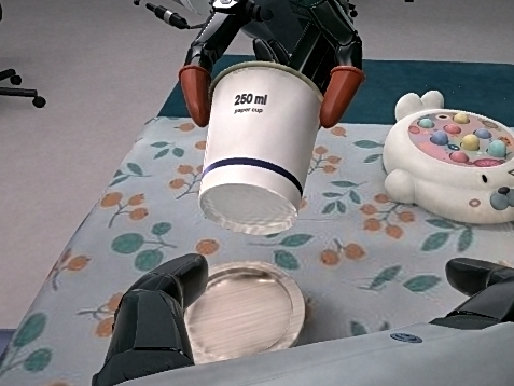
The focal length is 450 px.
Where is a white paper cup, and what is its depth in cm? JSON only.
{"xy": [249, 133], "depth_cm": 22.9}
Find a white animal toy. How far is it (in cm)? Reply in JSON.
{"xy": [429, 141], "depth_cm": 59.3}
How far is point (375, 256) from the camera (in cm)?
49.3
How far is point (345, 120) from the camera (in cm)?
73.8
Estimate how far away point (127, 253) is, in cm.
48.8
